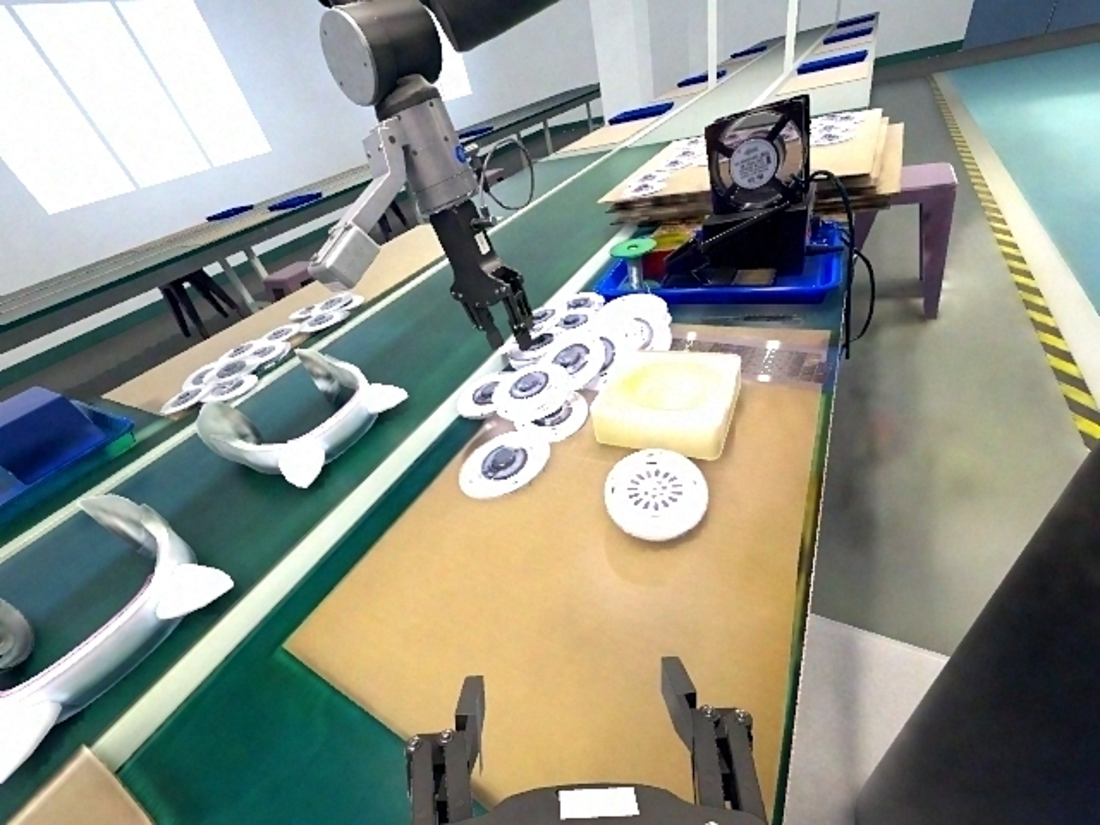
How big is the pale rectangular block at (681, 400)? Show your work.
True size ≈ 12.5 cm
Endpoints: (602, 388), (733, 409)
Apparent size = √((733 − 602)² + (409 − 388)²) = 133 px
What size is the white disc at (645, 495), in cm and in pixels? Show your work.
True size ≈ 8.3 cm
Endpoints: (605, 495), (707, 495)
Apparent size = 707 − 605 = 102 px
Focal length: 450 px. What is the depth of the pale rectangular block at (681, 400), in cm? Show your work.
Depth = focal length × true size / apparent size = 450 × 12.5 / 133 = 42.3 cm
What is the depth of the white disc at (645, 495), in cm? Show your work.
Depth = focal length × true size / apparent size = 450 × 8.3 / 102 = 36.6 cm
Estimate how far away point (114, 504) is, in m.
0.44
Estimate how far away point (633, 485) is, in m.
0.38
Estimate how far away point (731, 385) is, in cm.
42.1
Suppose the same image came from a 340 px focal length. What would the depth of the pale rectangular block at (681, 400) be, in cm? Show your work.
Depth = focal length × true size / apparent size = 340 × 12.5 / 133 = 32.0 cm
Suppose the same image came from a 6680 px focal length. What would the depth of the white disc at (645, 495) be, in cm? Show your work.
Depth = focal length × true size / apparent size = 6680 × 8.3 / 102 = 543.6 cm
